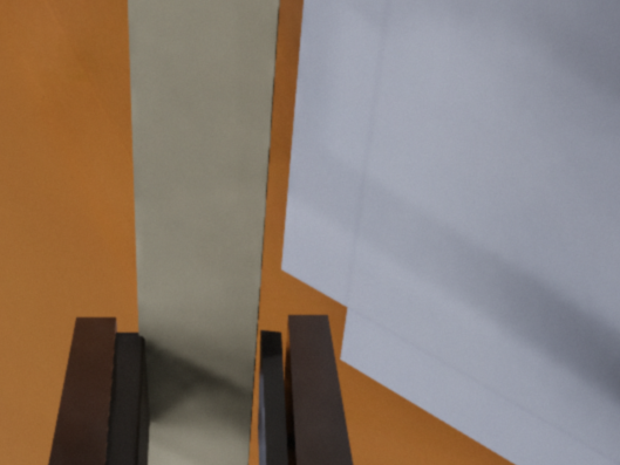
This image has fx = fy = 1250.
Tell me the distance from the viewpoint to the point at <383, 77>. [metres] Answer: 0.169 m
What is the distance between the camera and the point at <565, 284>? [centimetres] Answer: 17.1 cm
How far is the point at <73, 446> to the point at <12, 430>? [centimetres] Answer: 22.8 cm
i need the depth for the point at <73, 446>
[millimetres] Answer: 115 mm
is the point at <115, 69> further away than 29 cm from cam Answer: no
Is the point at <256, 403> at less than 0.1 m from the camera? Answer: no
